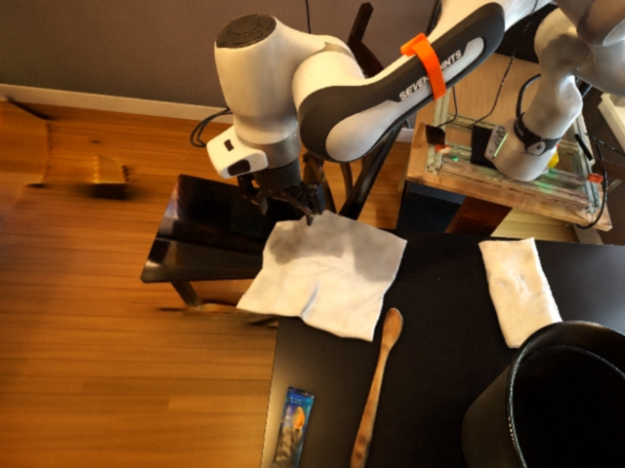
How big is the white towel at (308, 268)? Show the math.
Physical size ≈ 28.4 cm
Edge pixels: (262, 252), (383, 294)
Size in the image = √((383 - 262)² + (294 - 252)²) = 128 px
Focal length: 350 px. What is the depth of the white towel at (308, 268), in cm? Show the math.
Distance from the camera = focal length · physical size / size in the image = 350 · 28.4 / 128 = 77.7 cm
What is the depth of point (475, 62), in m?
0.396
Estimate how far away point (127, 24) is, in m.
1.604
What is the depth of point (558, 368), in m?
0.572
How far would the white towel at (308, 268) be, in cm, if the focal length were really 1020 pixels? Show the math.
Distance from the camera = focal length · physical size / size in the image = 1020 · 28.4 / 128 = 226.3 cm
